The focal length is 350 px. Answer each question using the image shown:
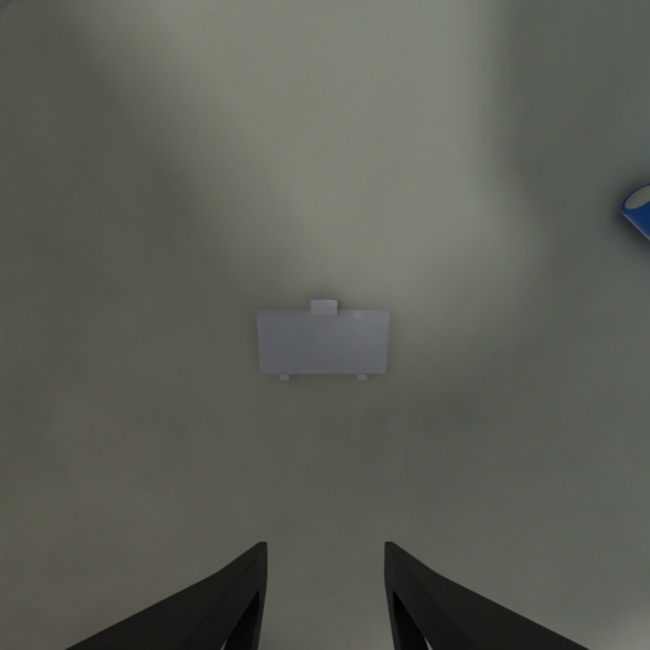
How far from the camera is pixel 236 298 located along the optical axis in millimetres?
151

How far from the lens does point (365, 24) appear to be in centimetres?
11.8

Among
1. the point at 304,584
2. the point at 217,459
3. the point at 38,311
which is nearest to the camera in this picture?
the point at 38,311

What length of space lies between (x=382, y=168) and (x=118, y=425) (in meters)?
0.168

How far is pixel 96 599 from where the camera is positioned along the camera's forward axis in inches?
8.59

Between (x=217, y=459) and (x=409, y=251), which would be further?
(x=217, y=459)

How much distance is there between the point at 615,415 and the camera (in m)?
0.177

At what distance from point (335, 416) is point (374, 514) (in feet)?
0.225

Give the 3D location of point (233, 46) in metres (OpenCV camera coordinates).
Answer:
(-0.031, -0.094, 0.119)

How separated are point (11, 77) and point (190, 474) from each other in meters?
0.178

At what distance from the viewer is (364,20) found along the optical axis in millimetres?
118

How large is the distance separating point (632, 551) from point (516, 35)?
0.279 m

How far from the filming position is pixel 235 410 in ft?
0.562

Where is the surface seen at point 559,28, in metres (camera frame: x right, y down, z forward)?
(0.079, -0.100, 0.120)

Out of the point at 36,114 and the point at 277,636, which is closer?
the point at 36,114

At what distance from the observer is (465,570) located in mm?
216

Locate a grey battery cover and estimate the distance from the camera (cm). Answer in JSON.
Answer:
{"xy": [280, 332], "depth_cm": 15.5}

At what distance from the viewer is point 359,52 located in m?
0.121
